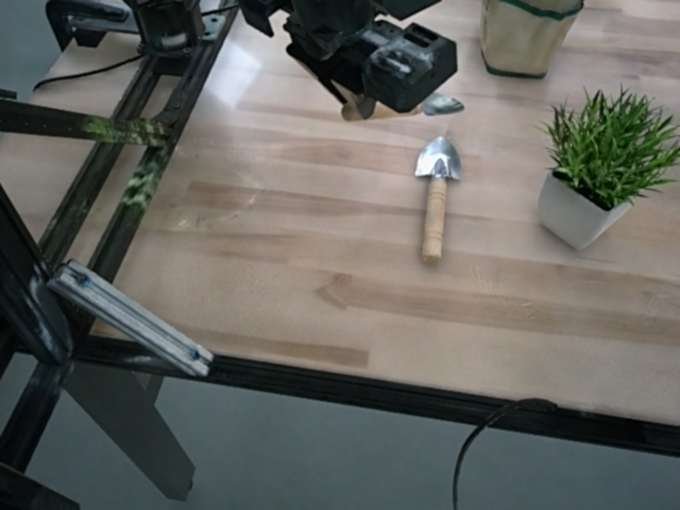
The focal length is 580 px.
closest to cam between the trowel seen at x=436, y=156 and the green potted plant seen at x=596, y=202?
The green potted plant
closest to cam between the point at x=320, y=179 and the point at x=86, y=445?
The point at x=320, y=179
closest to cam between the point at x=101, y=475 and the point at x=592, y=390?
The point at x=592, y=390
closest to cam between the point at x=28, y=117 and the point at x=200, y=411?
The point at x=28, y=117
